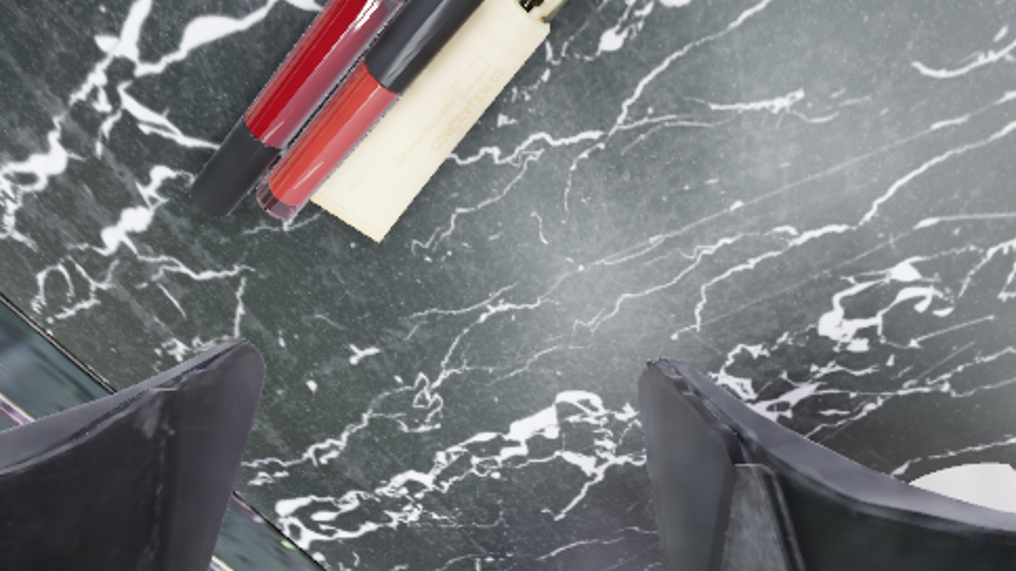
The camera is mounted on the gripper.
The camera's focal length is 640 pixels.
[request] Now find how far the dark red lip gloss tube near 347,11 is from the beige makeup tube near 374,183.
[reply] 54 mm
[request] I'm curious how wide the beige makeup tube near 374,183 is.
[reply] 22 mm
